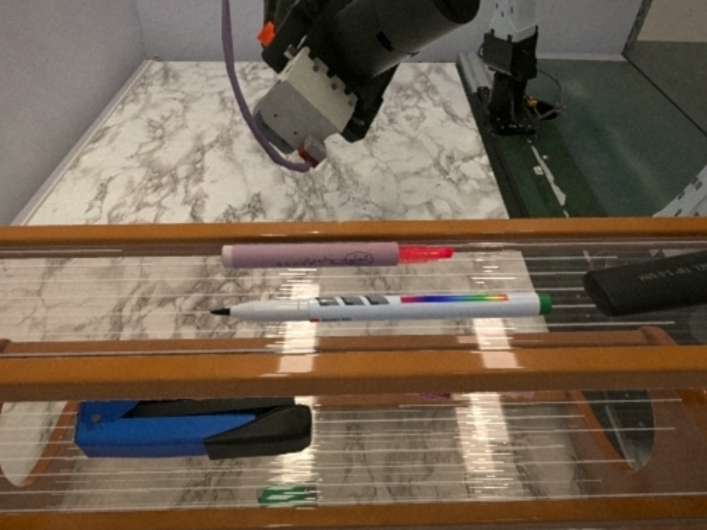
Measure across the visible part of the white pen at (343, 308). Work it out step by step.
Physical size ≈ 13.7 cm
Edges: (210, 312), (552, 304)
Apparent size = √((552 − 210)² + (312 − 304)²) = 342 px
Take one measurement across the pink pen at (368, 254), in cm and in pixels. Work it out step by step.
Physical size ≈ 10.3 cm
Edges: (221, 257), (453, 253)
Apparent size = √((453 − 221)² + (257 − 253)²) = 232 px
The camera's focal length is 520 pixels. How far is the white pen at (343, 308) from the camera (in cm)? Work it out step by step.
Depth = focal length × physical size ÷ apparent size = 520 × 13.7 ÷ 342 = 20.8 cm
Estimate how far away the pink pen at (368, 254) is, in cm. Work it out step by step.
Depth = focal length × physical size ÷ apparent size = 520 × 10.3 ÷ 232 = 23.1 cm
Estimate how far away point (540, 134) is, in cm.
93.9
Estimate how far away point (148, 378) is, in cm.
18.8
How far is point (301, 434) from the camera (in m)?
0.29
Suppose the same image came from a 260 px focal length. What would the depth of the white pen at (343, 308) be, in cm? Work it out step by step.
Depth = focal length × physical size ÷ apparent size = 260 × 13.7 ÷ 342 = 10.4 cm
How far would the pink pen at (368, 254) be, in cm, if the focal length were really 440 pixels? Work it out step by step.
Depth = focal length × physical size ÷ apparent size = 440 × 10.3 ÷ 232 = 19.5 cm
